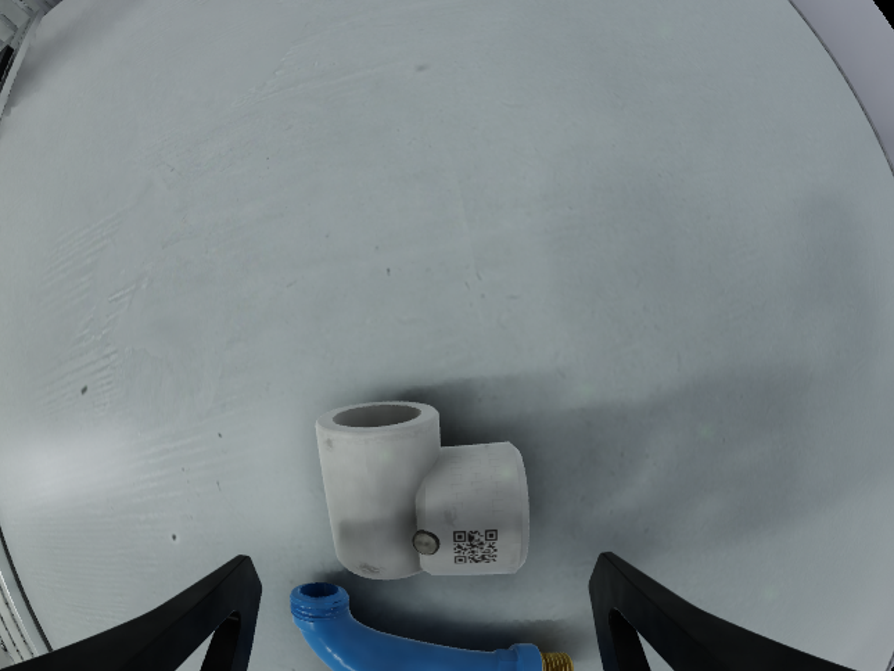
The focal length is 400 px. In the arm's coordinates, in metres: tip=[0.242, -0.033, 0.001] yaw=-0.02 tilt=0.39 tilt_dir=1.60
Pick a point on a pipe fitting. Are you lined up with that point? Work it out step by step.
Pipe fitting: pixel (395, 502)
Where the gripper would land: (425, 566)
Offset right in the image: about -0.007 m
Offset up in the image: about 0.020 m
Image right, in the arm's axes = (cos(yaw), sin(yaw)) = (cos(-0.02), sin(-0.02)) = (1.000, -0.020)
Image up, in the arm's axes = (-sin(yaw), cos(yaw)) = (0.020, 1.000)
Move = offset right * image right + offset up * image up = -0.007 * (1.000, -0.020) + 0.020 * (0.020, 1.000) = (-0.007, 0.020) m
Target = tip + move = (0.242, -0.033) + (-0.007, 0.020) = (0.235, -0.013) m
Length of the move = sqrt((-0.007)^2 + 0.020^2) = 0.021 m
Lined up (within 0.02 m)? 0.021 >= 0.02, so no
